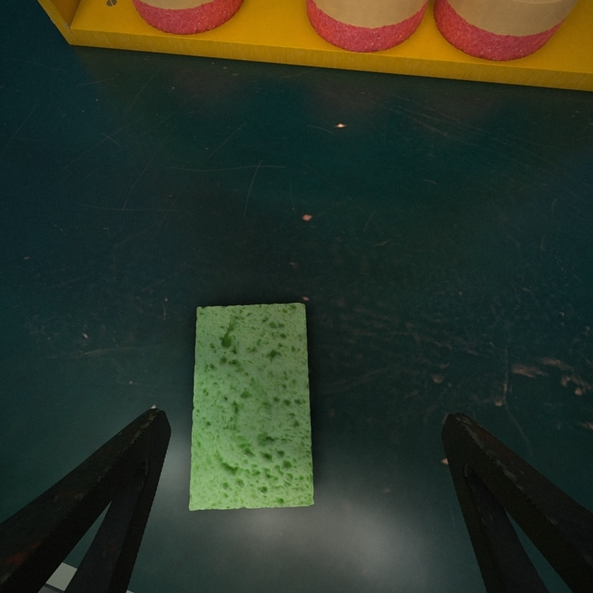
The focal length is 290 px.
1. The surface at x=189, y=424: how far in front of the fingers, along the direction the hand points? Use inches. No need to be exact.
2 in.
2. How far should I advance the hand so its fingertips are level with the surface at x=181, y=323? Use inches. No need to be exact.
4 in.
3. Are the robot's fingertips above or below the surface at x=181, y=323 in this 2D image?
Below.
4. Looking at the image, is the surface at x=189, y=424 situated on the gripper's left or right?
Left.
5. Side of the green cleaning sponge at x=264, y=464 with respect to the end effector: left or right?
Left.
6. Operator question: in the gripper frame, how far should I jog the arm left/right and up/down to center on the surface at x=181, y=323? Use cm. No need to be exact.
9 cm left and 4 cm down.
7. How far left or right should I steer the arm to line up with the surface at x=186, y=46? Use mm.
103 mm left.
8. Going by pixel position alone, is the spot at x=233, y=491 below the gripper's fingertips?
Yes.
